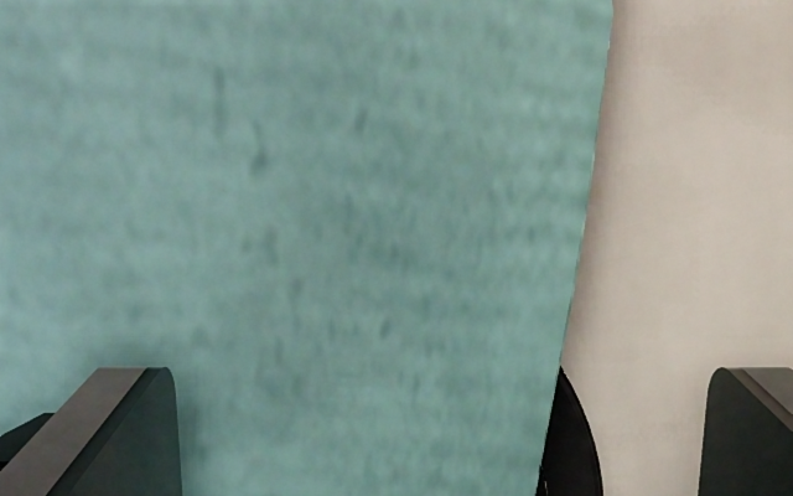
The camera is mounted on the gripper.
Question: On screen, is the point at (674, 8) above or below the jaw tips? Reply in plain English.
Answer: The point at (674, 8) appears above the jaw tips in the picture.

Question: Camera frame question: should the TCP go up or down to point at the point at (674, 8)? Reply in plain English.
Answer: In the wrist camera frame, the gripper points at the point at (674, 8) by going up.

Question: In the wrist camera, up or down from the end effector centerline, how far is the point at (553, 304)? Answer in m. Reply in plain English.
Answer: Viewed through the wrist-mounted camera, the point at (553, 304) is displaced vertically from the gripper's boresight by 0.014m up.

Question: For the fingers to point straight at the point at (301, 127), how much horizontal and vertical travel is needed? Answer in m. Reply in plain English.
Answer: Getting the TCP in line with the point at (301, 127) takes 0.016m left and 0.034m up.

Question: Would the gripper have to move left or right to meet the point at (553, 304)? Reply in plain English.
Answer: Horizontally, the point at (553, 304) is offset from the gripper to the right.

